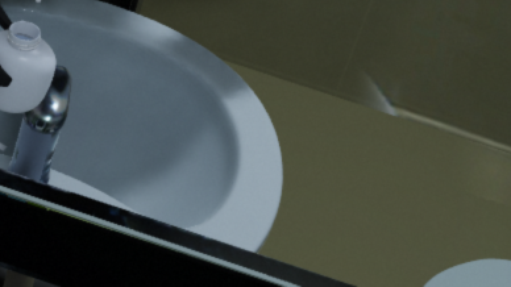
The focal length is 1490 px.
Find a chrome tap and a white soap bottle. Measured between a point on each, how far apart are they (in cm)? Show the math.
Chrome tap: pixel (37, 148), depth ≈ 174.9 cm
White soap bottle: pixel (23, 95), depth ≈ 165.6 cm
Offset in the image plane ≈ 7.0 cm
Depth offset = 174.9 - 165.6 = 9.3 cm
Total distance = sqrt(offset in the image plane^2 + depth offset^2) = sqrt(7.0^2 + 9.3^2) = 11.6 cm
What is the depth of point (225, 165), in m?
1.942
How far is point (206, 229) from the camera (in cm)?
179.2
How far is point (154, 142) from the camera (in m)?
2.042
